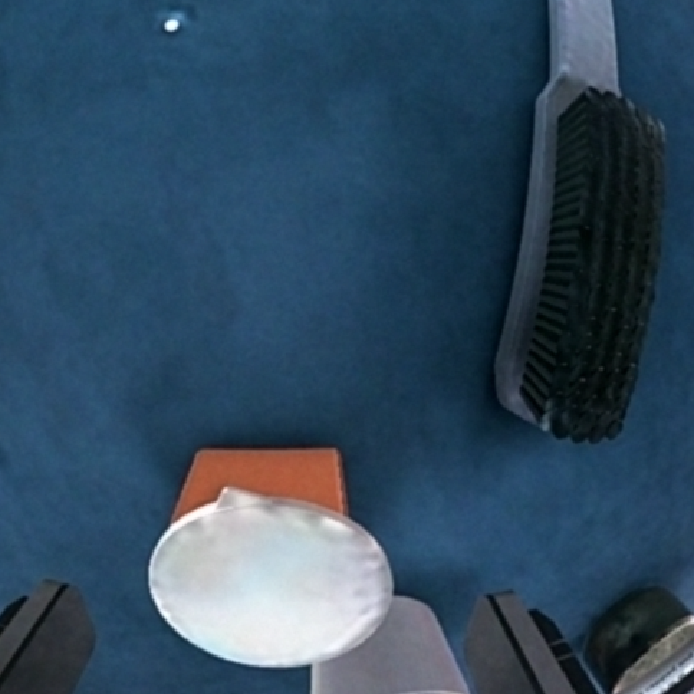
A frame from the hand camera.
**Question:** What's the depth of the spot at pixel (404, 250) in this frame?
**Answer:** Roughly 11.1 centimeters.

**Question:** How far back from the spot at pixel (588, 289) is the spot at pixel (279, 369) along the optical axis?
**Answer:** Roughly 2.2 centimeters.

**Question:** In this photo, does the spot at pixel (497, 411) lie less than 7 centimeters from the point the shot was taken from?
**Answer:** No.

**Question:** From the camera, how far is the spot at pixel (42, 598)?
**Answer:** Roughly 5.7 centimeters.

